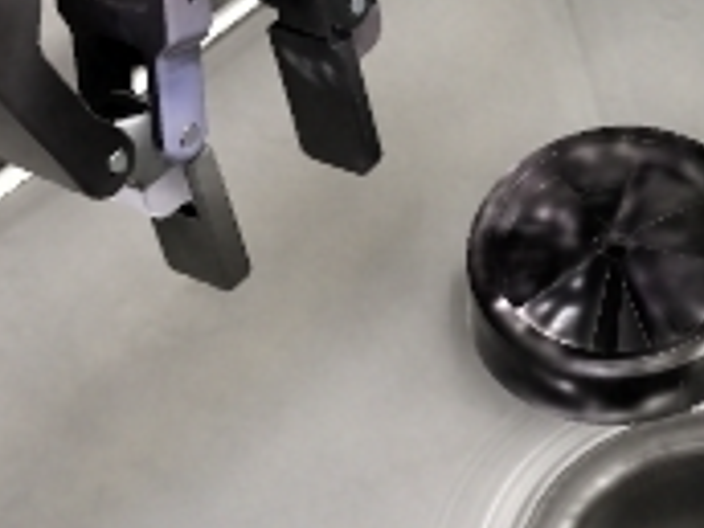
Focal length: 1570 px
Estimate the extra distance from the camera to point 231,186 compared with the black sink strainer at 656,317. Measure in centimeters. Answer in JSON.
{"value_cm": 7.8}
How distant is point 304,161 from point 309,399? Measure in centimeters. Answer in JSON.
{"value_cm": 9.8}
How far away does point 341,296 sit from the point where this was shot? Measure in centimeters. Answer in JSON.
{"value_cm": 47.5}
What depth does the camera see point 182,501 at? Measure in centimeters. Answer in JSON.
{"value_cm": 42.9}
